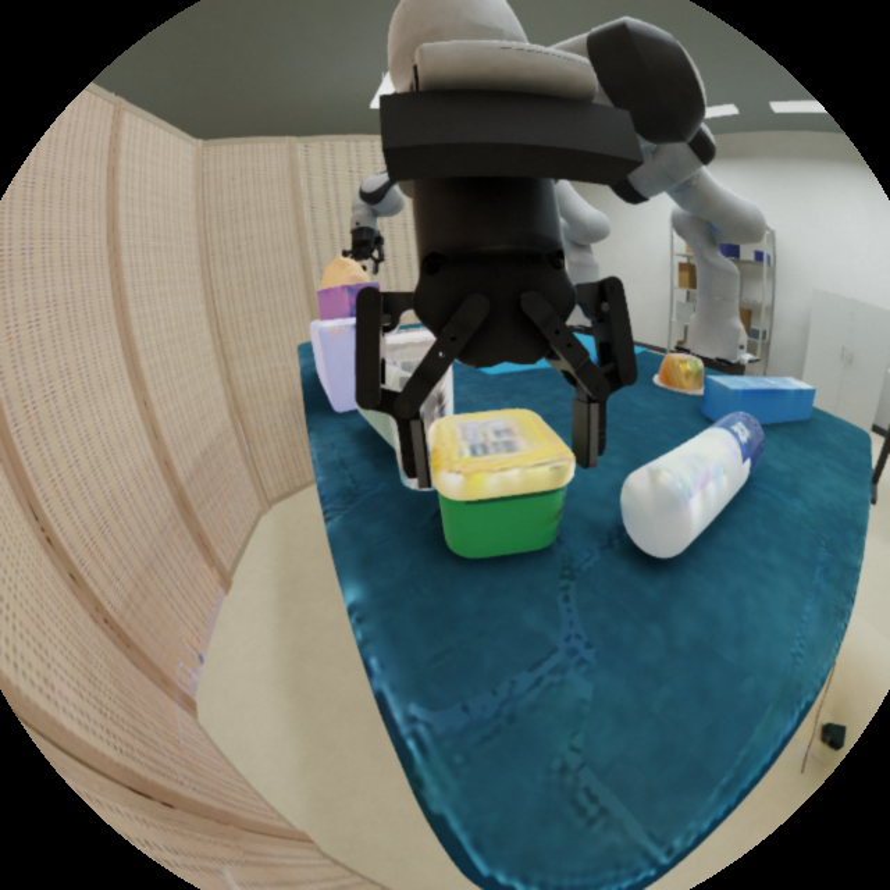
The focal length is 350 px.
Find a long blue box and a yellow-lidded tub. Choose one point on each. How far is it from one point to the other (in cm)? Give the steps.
Long blue box: at (719, 403), depth ≈ 31.0 cm
Yellow-lidded tub: at (509, 526), depth ≈ 17.4 cm
Offset across the image ≈ 29.2 cm
Depth offset = 31.0 − 17.4 = 13.6 cm
Straight-line distance = √(offset across the image² + depth offset²) = √(29.2² + 13.6²) = 32.2 cm
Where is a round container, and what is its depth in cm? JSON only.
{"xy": [677, 371], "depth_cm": 41.9}
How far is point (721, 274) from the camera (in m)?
0.54
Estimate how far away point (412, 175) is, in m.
0.10
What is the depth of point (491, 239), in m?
0.13
